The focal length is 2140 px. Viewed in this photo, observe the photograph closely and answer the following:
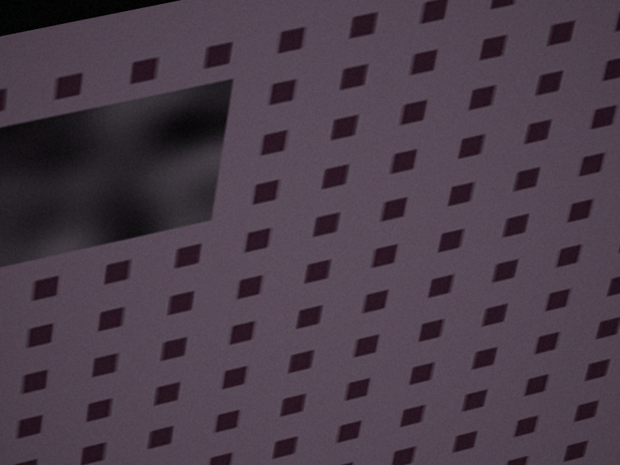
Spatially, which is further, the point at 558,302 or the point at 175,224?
the point at 558,302

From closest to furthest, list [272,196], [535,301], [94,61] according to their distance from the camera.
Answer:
[94,61], [272,196], [535,301]

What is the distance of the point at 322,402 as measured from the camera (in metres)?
0.601

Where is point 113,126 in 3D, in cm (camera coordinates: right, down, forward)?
(-4.9, -2.7, 53.5)

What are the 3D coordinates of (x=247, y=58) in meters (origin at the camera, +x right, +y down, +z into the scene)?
(-0.016, -0.044, 0.537)

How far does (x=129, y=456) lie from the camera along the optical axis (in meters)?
0.590

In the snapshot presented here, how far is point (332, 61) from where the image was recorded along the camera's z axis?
545mm

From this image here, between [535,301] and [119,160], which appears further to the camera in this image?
[535,301]

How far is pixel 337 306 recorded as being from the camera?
585 mm

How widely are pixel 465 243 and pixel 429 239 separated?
0.011 m

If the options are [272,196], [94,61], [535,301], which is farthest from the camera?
[535,301]

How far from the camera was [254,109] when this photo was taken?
545 mm

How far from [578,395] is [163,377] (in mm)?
128

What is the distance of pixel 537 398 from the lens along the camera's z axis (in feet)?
2.047

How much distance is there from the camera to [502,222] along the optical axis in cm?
58.7

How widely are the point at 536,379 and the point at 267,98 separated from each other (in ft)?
0.434

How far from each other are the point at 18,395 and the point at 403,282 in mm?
109

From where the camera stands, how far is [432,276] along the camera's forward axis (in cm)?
59.0

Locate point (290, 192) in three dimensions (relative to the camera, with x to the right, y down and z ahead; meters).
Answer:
(-0.005, -0.010, 0.561)

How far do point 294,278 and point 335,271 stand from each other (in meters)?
0.011

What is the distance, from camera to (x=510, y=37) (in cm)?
55.7

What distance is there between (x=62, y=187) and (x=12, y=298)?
0.034 meters

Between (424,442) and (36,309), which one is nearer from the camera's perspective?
(36,309)
